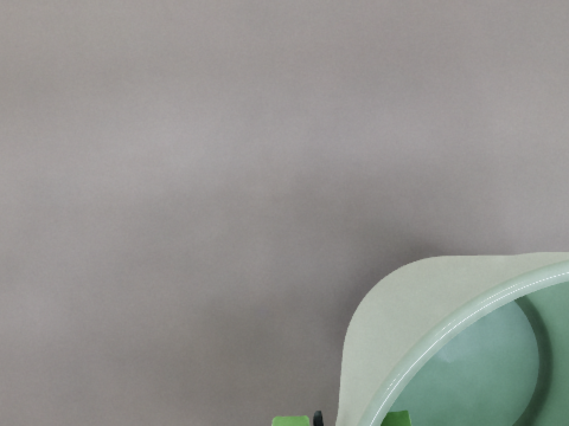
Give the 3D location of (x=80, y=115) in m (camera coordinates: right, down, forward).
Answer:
(-0.069, -0.033, 0.304)

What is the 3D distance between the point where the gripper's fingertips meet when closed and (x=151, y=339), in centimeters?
15.8

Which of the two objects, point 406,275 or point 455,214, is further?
point 455,214

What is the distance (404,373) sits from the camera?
0.13m

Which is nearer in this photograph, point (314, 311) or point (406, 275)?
point (406, 275)

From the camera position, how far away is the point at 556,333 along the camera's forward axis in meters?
0.27

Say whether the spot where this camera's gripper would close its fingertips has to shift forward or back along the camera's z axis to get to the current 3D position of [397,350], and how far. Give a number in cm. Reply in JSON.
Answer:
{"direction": "back", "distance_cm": 2.0}

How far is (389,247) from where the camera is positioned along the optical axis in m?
0.31

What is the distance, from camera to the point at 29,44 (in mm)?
303

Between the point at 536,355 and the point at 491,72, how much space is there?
0.10 meters

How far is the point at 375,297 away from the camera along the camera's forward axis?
24.9 centimetres

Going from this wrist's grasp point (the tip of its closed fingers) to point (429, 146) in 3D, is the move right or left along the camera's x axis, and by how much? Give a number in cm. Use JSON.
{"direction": "right", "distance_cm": 3.9}

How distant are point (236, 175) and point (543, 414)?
4.90 inches

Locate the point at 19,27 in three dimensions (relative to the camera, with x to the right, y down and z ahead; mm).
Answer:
(-89, -62, 302)

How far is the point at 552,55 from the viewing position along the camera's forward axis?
0.31 meters

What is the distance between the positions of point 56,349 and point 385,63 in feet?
0.48

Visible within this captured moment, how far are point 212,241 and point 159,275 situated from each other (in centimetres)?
2.1

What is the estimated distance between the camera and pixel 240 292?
1.009 feet

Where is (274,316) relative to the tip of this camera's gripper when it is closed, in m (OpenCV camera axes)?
(-0.014, -0.009, 0.150)

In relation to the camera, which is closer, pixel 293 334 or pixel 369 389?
pixel 369 389

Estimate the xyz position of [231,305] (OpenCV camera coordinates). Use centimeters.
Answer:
(-1.8, 3.2, 30.8)

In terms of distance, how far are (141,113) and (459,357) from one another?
0.13 metres

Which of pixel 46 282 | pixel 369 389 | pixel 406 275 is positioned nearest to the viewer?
pixel 369 389

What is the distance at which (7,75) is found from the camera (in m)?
0.30

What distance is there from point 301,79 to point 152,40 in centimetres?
5.2

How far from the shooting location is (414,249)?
0.31 meters

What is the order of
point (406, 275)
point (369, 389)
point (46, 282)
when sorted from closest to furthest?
point (369, 389)
point (406, 275)
point (46, 282)
